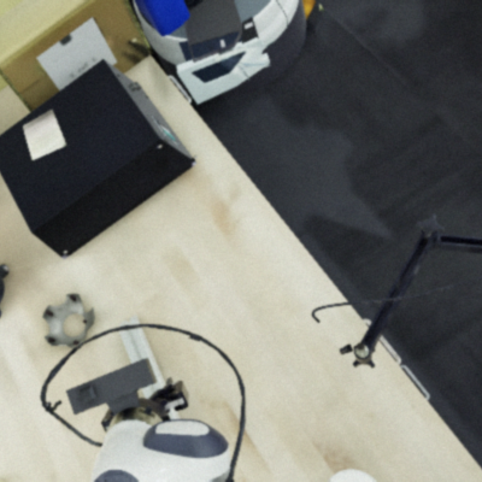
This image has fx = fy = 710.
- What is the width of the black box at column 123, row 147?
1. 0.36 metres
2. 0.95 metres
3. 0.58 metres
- 1. 0.36 metres
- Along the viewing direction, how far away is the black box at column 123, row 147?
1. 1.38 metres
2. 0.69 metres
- 1. 1.38 metres
